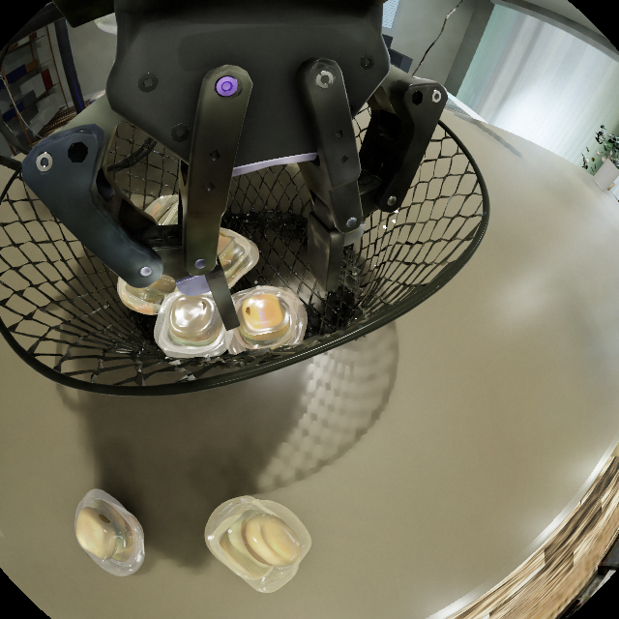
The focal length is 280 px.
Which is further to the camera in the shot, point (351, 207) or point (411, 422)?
point (411, 422)

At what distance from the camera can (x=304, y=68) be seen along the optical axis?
0.05 meters

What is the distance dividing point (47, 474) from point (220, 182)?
19.7 centimetres

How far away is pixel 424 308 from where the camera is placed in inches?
7.25

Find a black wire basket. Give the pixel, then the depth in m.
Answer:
[351,331], 0.050 m

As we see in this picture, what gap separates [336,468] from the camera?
130mm

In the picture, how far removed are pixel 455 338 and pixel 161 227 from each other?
18.6 cm

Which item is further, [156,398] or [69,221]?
[156,398]

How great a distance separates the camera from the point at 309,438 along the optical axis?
0.14 meters

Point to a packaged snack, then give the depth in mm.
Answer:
(250, 552), 76 mm

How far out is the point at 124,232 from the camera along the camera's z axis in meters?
0.07

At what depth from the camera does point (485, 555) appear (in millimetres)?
105

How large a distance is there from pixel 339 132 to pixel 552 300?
0.955 feet

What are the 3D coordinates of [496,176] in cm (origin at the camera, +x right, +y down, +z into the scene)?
(27.9, -19.8, 31.5)

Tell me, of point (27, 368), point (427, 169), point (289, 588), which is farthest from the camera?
point (427, 169)

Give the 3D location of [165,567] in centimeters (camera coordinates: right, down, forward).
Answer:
(-7.7, 13.9, 8.9)

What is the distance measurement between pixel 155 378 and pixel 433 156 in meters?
0.38

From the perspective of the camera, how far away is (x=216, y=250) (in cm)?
8.8

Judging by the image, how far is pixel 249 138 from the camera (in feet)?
0.22
